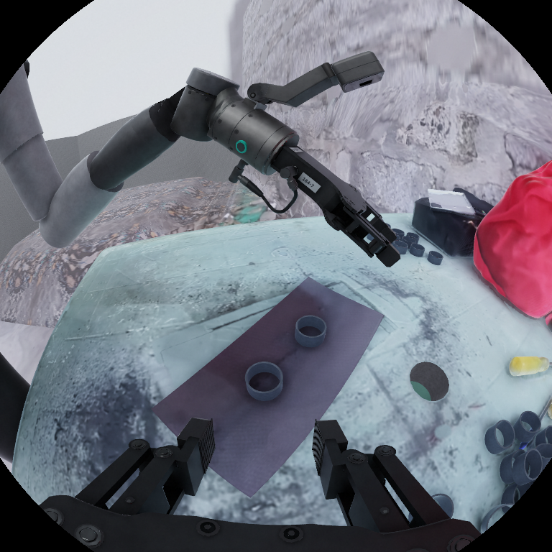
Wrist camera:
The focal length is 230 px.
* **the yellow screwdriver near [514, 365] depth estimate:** 5.3in
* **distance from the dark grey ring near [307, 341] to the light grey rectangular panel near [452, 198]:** 18.7in
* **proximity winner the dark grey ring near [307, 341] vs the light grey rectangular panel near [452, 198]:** the dark grey ring
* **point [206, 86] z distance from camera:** 6.6in
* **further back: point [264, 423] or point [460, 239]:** point [460, 239]
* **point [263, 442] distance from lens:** 5.2in
